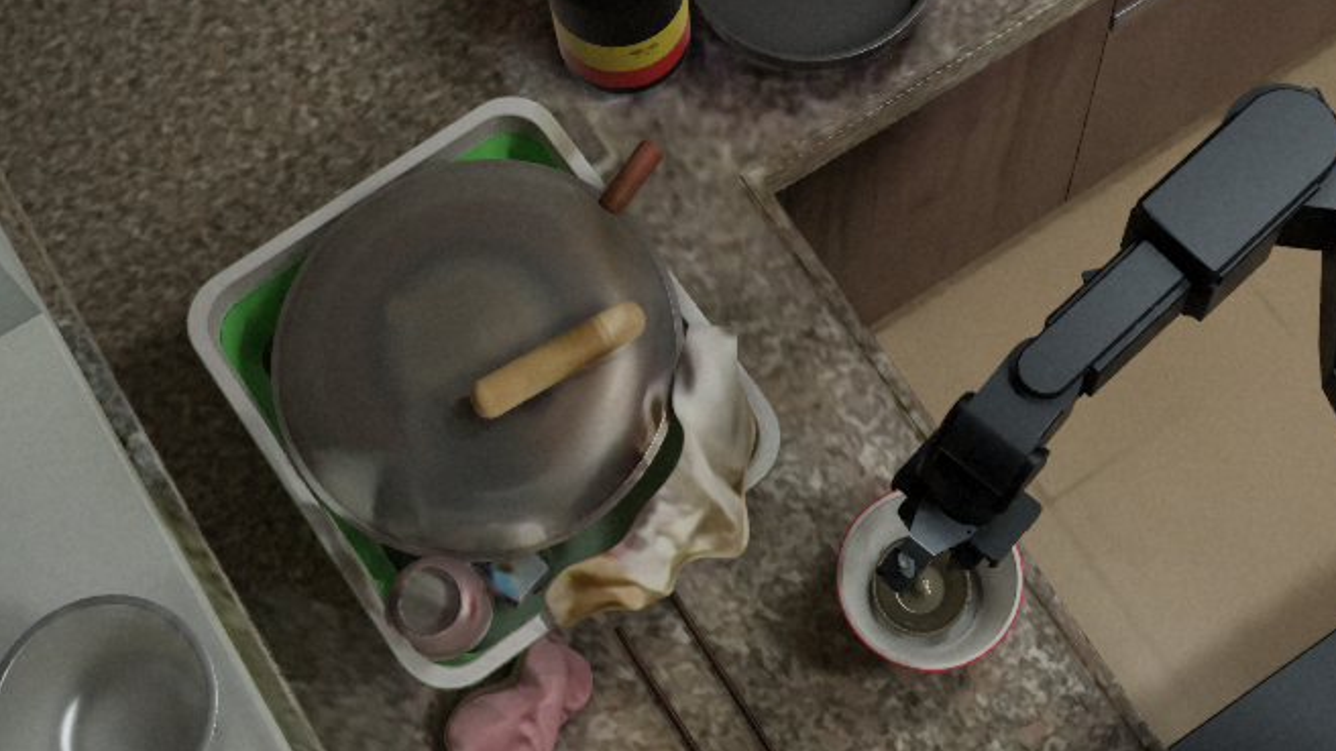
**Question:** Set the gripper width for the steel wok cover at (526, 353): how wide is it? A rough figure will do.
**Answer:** 0.3 meters.

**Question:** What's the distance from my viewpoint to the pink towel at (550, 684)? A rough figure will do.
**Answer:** 2.0 meters.

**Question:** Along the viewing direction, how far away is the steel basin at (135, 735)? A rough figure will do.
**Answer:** 1.9 meters.

